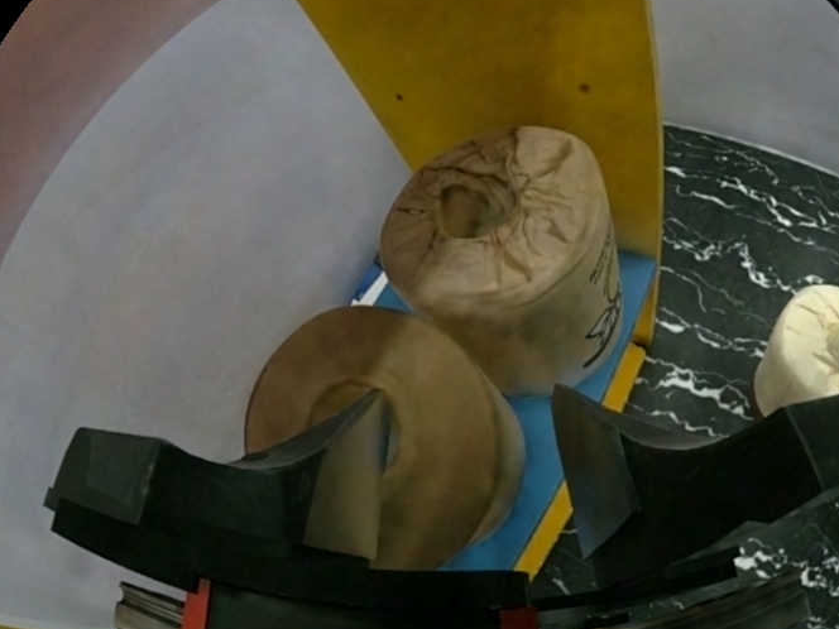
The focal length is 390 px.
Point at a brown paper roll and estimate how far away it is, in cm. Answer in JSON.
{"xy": [506, 200], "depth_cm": 17.3}
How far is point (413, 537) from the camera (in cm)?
12.1
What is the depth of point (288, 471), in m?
0.065
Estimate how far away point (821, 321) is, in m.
0.204
